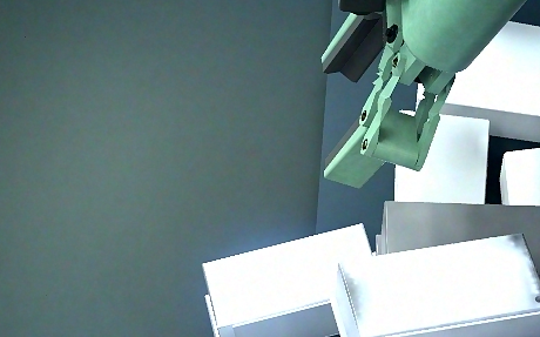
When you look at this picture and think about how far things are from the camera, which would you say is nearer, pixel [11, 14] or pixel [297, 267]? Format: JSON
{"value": "pixel [297, 267]"}
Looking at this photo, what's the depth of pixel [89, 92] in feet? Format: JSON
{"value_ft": 4.6}
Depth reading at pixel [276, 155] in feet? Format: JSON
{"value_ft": 4.4}
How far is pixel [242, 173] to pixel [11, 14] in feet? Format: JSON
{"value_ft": 0.7}
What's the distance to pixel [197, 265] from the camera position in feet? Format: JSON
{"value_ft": 4.2}
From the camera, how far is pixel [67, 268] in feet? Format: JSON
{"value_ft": 4.2}
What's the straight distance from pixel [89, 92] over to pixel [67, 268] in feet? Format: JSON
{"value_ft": 0.5}
